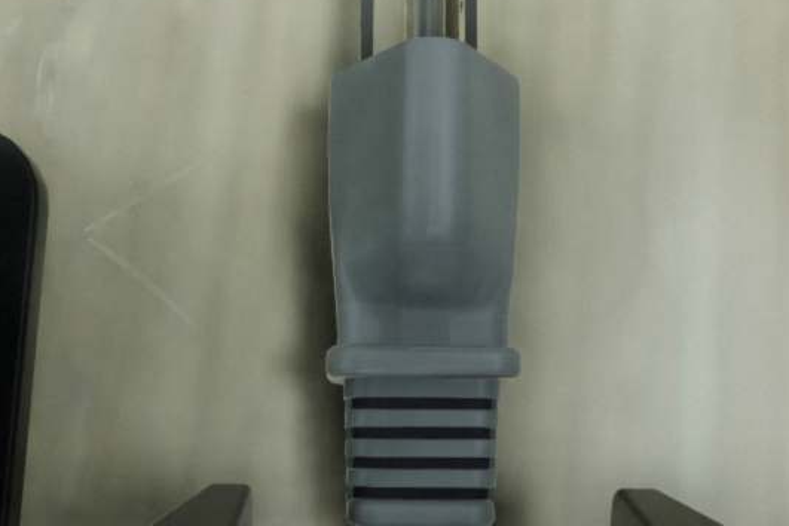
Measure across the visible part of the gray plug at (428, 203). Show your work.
True size ≈ 2.2 cm
Edges: (328, 203), (520, 203)
Size in the image = 520 - 328 = 192 px
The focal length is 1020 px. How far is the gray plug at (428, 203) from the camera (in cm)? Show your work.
Distance from the camera = focal length × true size / size in the image = 1020 × 2.2 / 192 = 11.7 cm
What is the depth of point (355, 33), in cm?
13.5
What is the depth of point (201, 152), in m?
0.13
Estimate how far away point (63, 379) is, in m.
0.12
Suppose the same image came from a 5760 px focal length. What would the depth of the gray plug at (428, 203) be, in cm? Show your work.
Distance from the camera = focal length × true size / size in the image = 5760 × 2.2 / 192 = 66.0 cm
